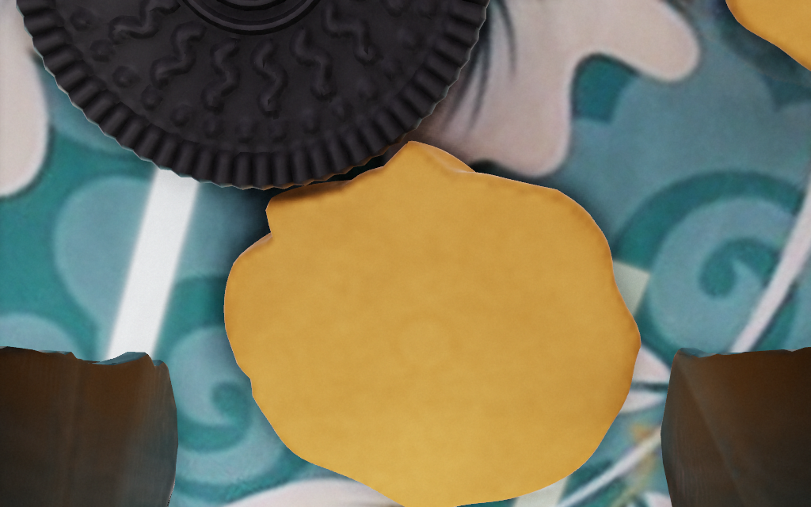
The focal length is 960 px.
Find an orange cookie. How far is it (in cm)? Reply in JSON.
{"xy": [477, 330], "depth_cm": 9.8}
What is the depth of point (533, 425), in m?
0.101
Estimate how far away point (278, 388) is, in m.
0.104
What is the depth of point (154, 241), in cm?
10.9
